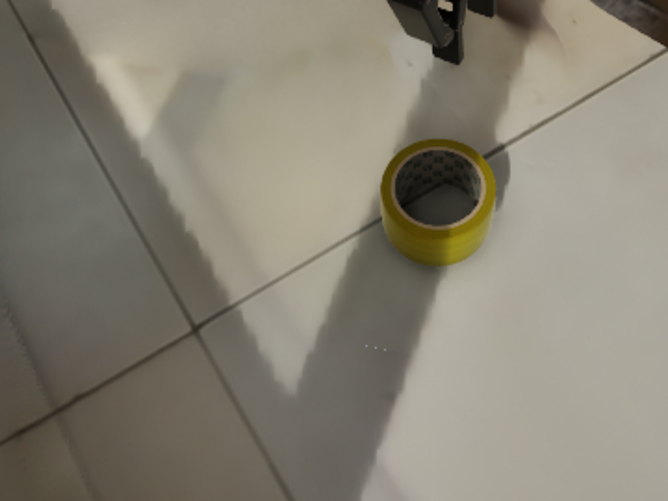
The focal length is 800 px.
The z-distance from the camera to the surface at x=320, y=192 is 74 cm.
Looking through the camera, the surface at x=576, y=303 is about 67 cm away.
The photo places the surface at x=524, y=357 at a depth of 66 cm.
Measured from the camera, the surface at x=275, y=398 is 66 cm away.
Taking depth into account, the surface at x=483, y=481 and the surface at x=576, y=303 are 17 cm apart.
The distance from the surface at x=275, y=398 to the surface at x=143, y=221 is 21 cm.
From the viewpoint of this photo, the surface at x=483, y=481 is 62 cm away.
